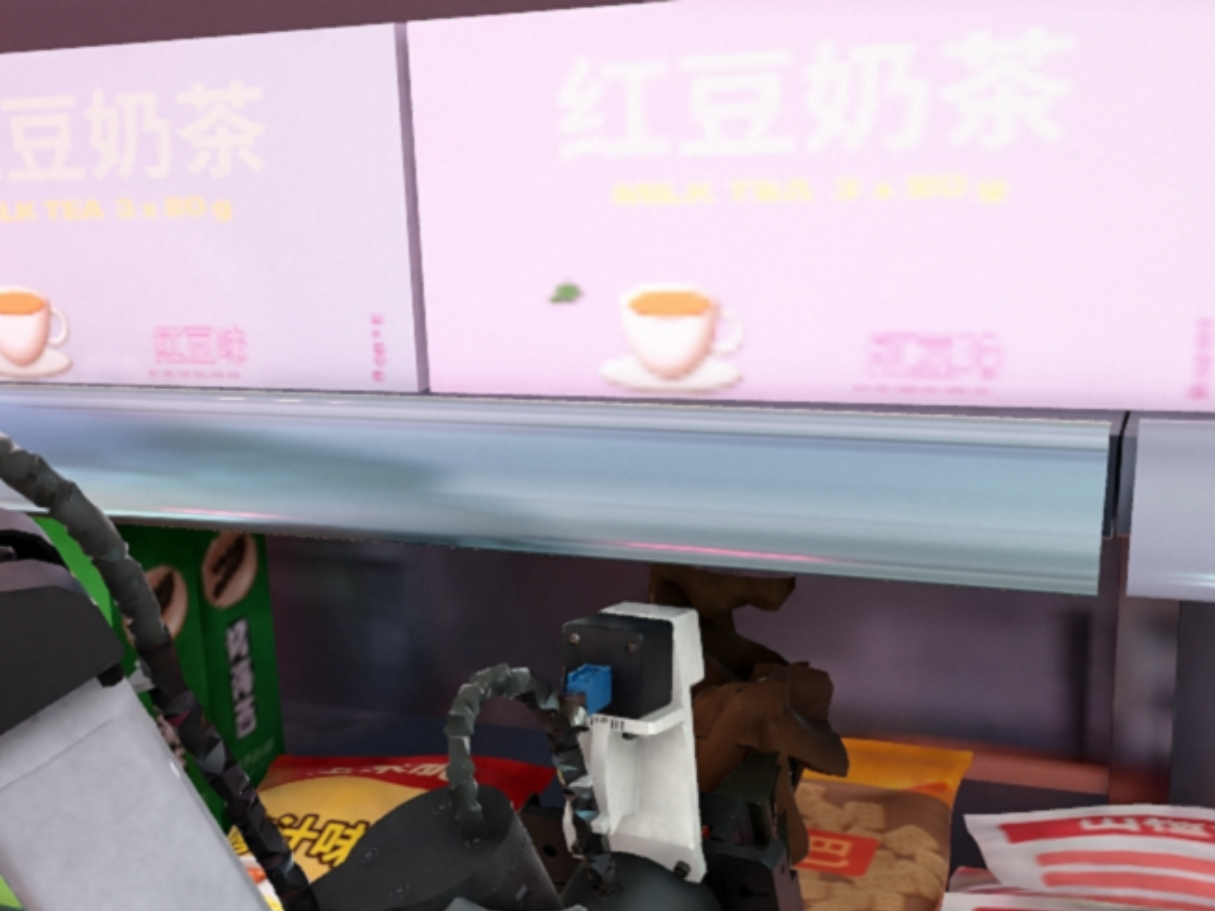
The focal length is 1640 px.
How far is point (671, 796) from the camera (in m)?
0.553
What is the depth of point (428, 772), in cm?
80.4
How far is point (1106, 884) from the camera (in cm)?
67.6
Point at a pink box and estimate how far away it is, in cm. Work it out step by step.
Position in the image: (292, 199)
Endpoints: (107, 44), (133, 384)
Size in pixels = √((133 − 107)² + (384 − 44)²) = 341 px
Physical size ≈ 13.5 cm
Distance from the camera = focal length × physical size ÷ size in pixels = 1640 × 13.5 ÷ 341 = 64.9 cm
